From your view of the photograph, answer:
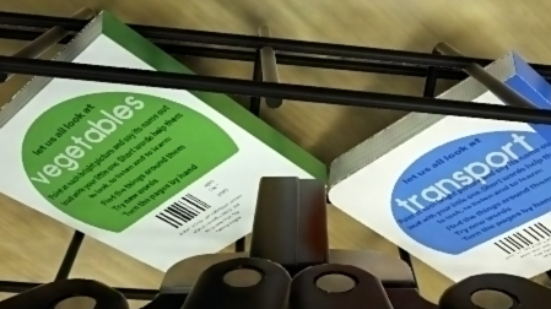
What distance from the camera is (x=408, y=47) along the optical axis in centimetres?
28.3

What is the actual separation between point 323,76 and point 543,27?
8.8 centimetres

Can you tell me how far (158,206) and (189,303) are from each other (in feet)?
0.642

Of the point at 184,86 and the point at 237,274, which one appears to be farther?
the point at 184,86

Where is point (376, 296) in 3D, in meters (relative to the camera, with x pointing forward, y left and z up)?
(0.084, -0.012, -0.017)

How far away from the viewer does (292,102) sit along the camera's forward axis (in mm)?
291

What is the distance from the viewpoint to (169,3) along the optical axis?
275 mm

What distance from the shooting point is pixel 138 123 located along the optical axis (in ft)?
0.793

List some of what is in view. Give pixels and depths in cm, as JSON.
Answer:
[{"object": "black wire holder", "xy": [275, 90], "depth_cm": 17.4}]

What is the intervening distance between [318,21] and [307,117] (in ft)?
0.130

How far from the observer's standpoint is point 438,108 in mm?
176

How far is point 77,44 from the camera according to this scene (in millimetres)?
224

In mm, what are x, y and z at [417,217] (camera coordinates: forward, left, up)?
(278, -55, -25)

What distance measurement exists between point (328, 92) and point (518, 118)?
4.8cm

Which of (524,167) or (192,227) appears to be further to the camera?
(192,227)

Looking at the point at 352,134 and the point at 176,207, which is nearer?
the point at 176,207

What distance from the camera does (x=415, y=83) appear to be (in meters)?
0.289

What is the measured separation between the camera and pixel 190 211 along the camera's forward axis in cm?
27.8
